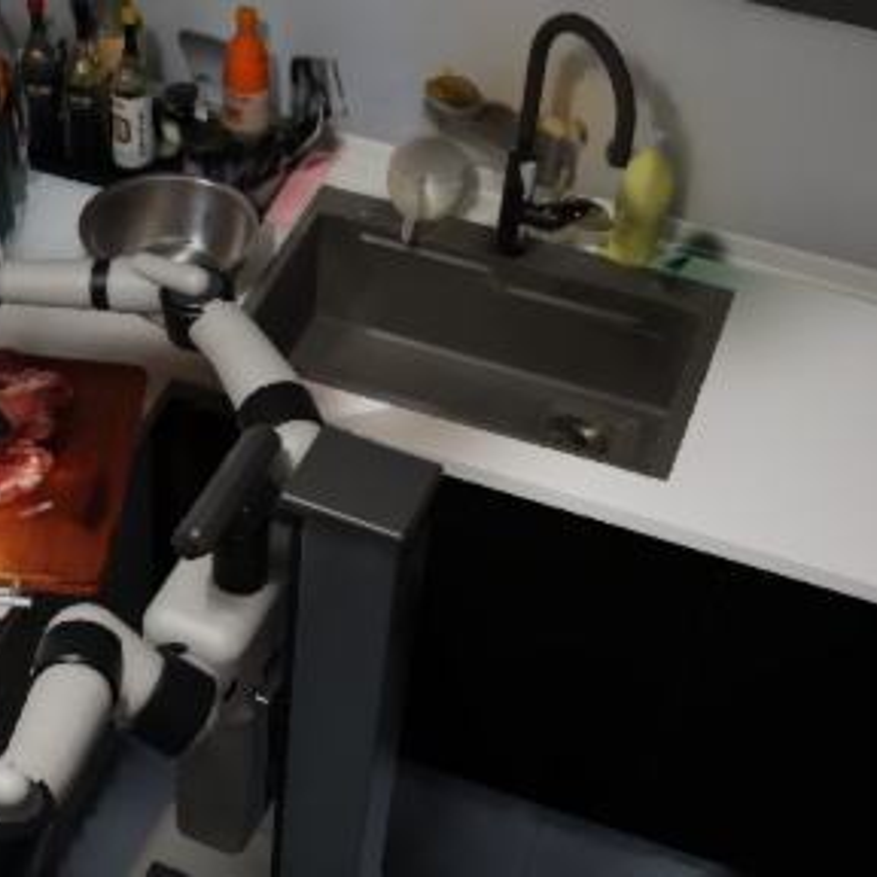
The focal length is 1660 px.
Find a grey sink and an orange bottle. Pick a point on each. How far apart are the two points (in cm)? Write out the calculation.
Grey sink: at (324, 321), depth ≈ 273.2 cm
Orange bottle: at (239, 92), depth ≈ 256.6 cm
Gap across the image ≈ 36.6 cm
Depth gap = 273.2 − 256.6 = 16.6 cm
Straight-line distance = √(gap across the image² + depth gap²) = √(36.6² + 16.6²) = 40.2 cm
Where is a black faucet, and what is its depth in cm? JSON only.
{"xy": [525, 187], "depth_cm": 244.4}
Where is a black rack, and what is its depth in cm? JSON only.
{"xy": [278, 156], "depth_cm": 263.1}
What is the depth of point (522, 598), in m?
2.370
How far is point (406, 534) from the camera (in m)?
1.528
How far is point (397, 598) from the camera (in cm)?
160.3
